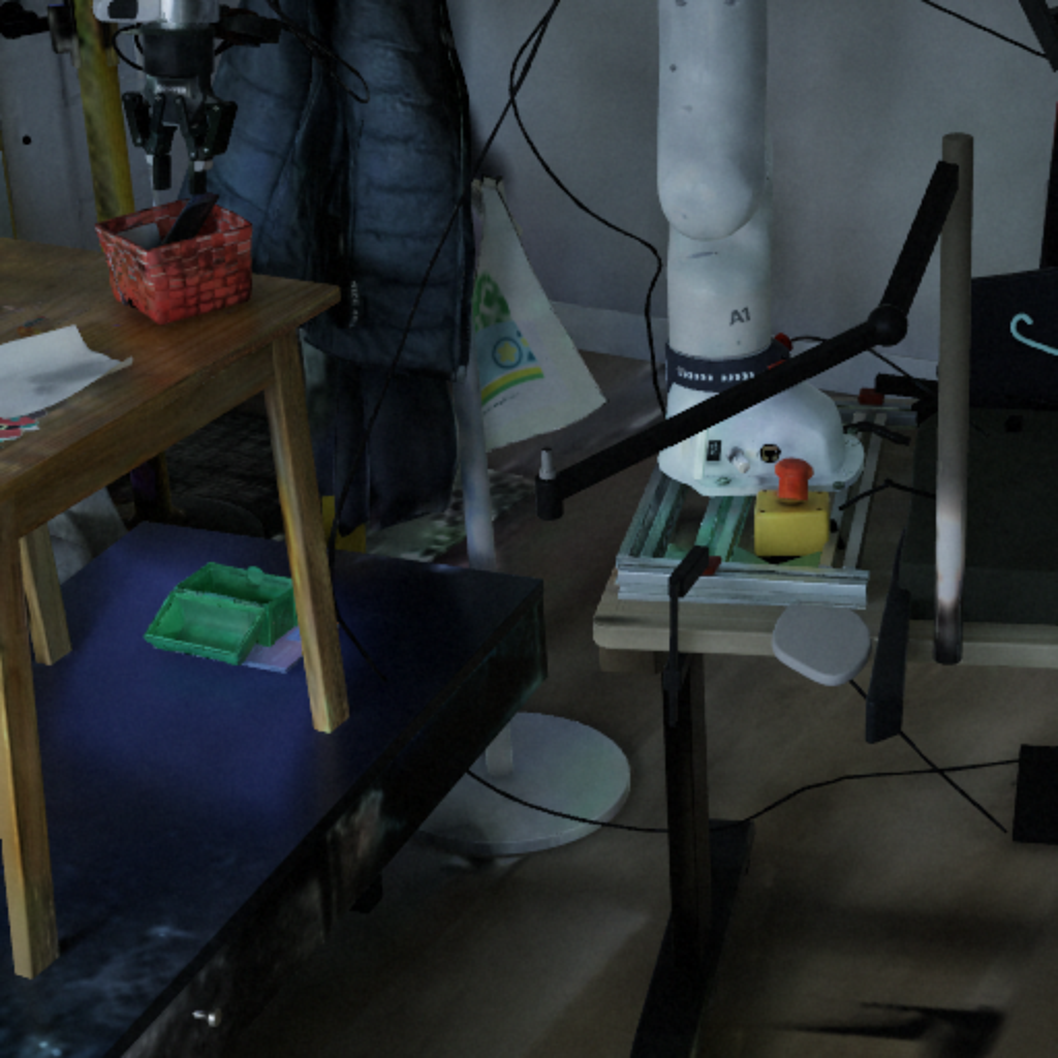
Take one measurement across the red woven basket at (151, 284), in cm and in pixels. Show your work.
True size ~ 16.5 cm
Edges: (109, 278), (251, 240)
Size in the image = sqrt((251 - 109)**2 + (278 - 240)**2) = 147 px
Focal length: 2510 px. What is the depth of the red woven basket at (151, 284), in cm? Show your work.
Depth = focal length * true size / size in the image = 2510 * 16.5 / 147 = 281.7 cm
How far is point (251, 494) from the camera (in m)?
4.542
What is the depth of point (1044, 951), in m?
3.145
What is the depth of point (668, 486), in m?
2.746
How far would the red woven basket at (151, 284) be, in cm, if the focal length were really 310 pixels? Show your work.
Depth = focal length * true size / size in the image = 310 * 16.5 / 147 = 34.8 cm
